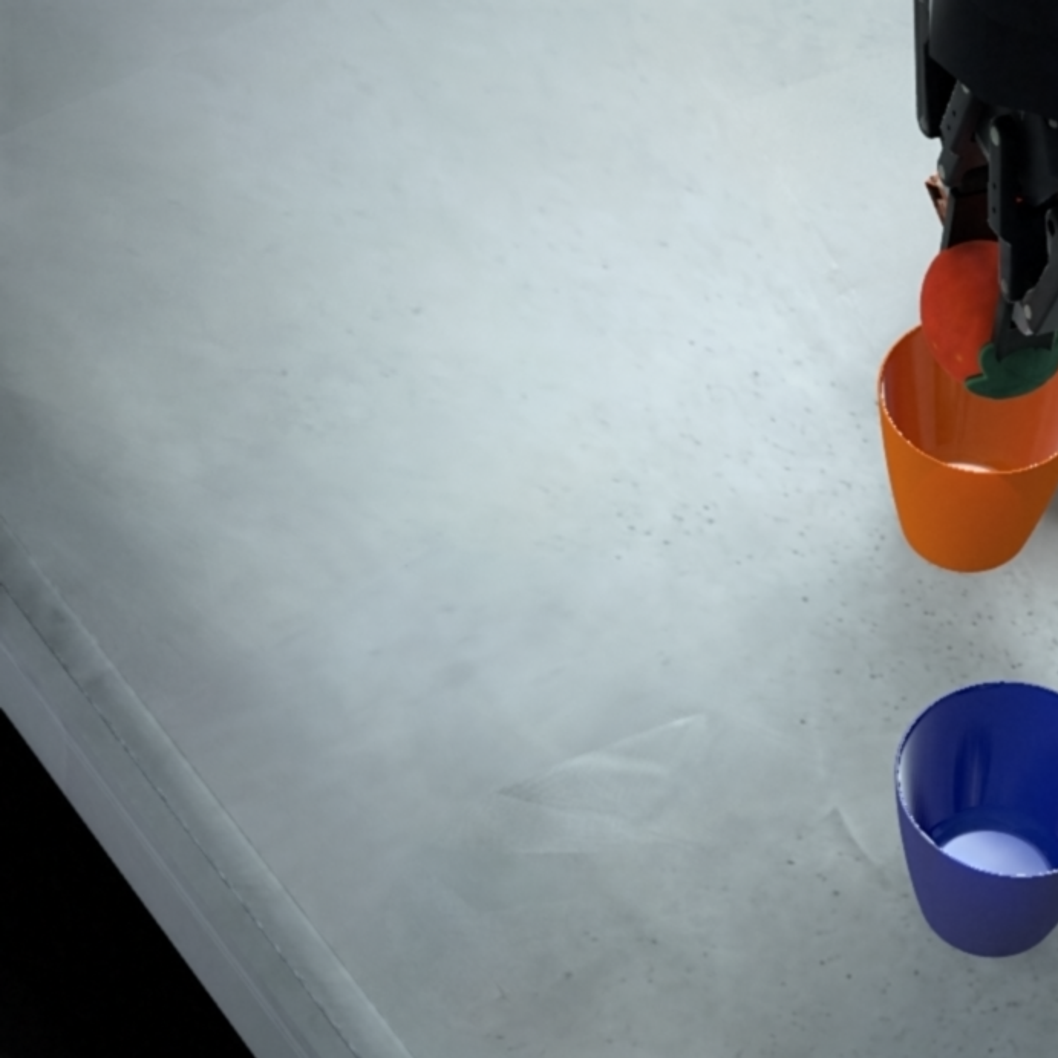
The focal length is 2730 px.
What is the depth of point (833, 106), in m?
1.191
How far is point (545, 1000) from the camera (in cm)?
92.9
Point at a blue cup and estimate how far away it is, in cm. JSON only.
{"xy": [982, 853], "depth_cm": 95.8}
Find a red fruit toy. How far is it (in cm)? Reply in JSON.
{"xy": [962, 345], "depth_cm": 93.7}
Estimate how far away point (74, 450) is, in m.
1.063
